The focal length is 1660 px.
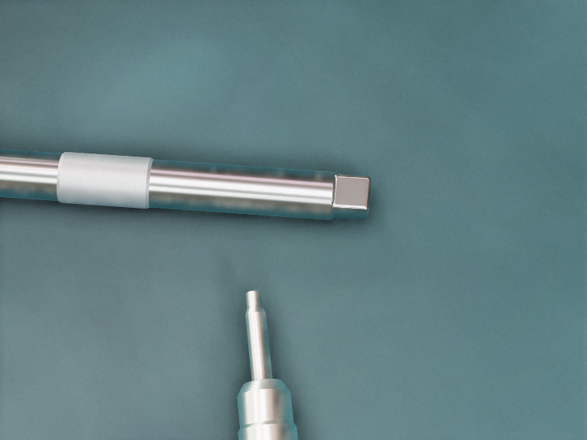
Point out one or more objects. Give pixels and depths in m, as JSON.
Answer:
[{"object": "steel extension bar", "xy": [238, 180], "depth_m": 0.422}]

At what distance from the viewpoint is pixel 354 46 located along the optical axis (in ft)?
1.458

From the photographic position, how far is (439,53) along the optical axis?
0.444 m

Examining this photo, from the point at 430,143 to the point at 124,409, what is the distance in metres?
0.106

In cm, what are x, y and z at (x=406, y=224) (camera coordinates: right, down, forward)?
(2.9, 0.1, 43.1)

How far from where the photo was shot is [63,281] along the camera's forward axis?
0.428 meters

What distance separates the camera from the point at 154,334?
1.389 feet

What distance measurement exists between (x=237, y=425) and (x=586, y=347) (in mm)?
91

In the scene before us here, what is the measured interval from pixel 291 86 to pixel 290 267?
50 mm

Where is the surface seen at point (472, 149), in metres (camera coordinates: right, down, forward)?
(0.047, -0.019, 0.436)

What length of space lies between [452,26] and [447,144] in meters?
0.034

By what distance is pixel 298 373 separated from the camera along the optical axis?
42.0cm

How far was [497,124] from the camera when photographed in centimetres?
43.8

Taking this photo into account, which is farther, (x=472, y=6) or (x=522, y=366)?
(x=472, y=6)

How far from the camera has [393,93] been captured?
1.446 ft

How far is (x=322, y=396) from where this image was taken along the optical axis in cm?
41.9
